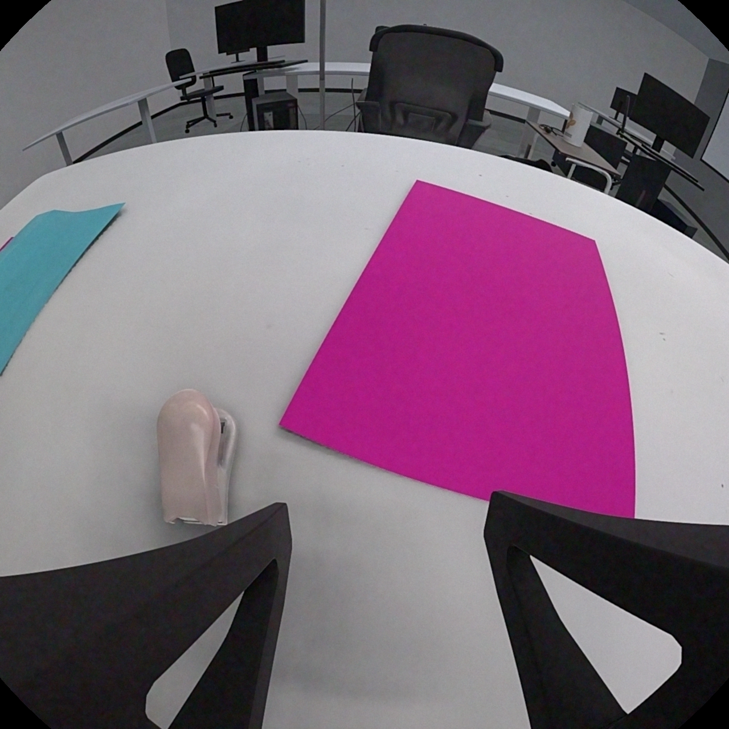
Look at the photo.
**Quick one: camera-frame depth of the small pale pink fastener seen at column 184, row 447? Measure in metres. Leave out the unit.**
0.117

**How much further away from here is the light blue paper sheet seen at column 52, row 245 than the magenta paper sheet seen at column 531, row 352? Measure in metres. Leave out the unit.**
0.056

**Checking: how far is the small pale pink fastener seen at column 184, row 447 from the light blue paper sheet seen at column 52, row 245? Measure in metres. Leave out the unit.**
0.378

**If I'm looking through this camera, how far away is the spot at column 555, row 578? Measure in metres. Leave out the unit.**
0.121

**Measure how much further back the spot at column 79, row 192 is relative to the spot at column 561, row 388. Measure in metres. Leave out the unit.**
0.180

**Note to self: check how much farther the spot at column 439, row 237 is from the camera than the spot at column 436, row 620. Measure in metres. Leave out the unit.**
0.151

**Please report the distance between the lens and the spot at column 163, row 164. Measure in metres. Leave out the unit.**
0.384

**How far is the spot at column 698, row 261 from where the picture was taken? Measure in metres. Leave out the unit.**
0.344

